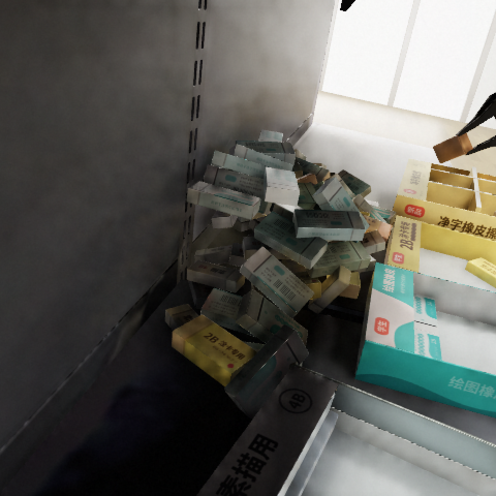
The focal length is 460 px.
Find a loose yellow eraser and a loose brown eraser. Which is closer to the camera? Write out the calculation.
Loose yellow eraser: pixel (206, 333), depth ~ 29.6 cm
Loose brown eraser: pixel (451, 145), depth ~ 56.3 cm
Comparison: 29.6 < 56.3
Closer to the camera: loose yellow eraser
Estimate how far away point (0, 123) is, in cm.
16.2
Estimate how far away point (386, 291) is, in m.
0.365
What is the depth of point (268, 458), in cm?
21.4
